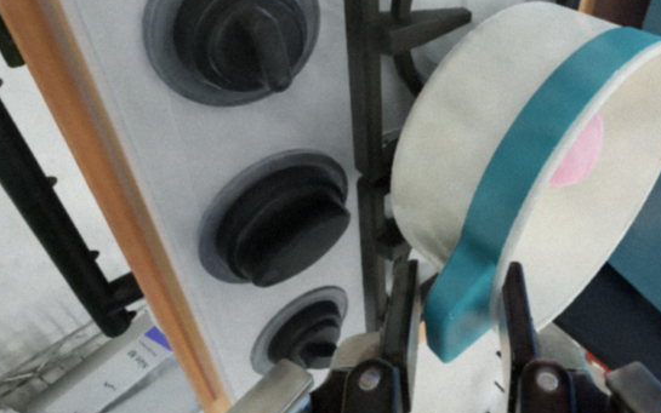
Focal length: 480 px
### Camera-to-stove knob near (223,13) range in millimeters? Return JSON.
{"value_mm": 125}

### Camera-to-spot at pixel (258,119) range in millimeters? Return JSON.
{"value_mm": 167}

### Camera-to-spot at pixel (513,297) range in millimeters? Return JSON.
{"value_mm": 132}

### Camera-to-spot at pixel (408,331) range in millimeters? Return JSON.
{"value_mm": 130}

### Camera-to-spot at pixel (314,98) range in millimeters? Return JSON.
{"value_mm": 173}

